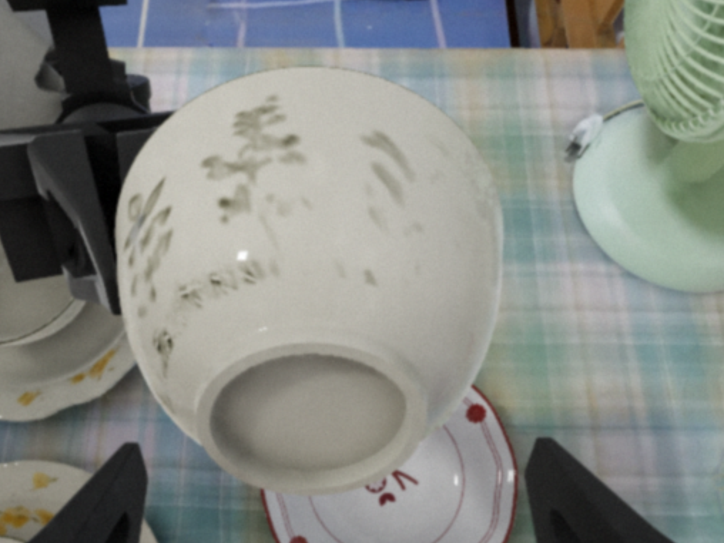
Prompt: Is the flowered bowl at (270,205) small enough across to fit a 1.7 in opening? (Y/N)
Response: N.

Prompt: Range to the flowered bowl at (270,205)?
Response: 0.132 m.

